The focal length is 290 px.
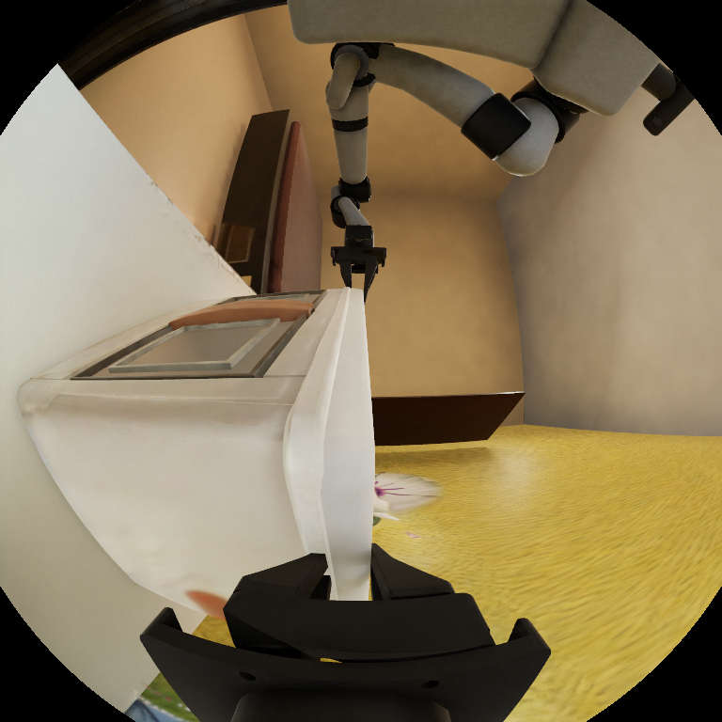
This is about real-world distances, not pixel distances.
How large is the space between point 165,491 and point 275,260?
1.77 meters

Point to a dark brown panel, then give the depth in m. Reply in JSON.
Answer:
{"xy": [396, 421], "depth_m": 1.968}

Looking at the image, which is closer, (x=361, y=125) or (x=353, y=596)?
(x=353, y=596)

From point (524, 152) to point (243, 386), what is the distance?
1.295 feet

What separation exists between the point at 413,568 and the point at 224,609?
65 mm

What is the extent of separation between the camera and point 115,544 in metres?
0.17

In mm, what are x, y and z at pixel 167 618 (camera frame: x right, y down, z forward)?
(-50, 67, 43)

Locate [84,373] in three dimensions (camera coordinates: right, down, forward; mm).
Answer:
(-217, 10, 157)

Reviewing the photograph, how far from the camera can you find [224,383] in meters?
0.13

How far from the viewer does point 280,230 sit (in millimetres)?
1723

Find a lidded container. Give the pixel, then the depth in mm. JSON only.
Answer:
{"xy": [349, 471], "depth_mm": 96}

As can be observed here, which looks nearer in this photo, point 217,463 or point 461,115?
point 217,463

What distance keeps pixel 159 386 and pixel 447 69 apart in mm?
453

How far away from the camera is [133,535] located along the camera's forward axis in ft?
0.49

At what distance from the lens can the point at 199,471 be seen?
0.11 m

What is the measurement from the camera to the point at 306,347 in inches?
6.86

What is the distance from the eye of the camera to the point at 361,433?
10.5 centimetres

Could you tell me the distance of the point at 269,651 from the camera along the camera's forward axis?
0.06 m

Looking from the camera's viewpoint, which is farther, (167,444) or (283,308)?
(283,308)
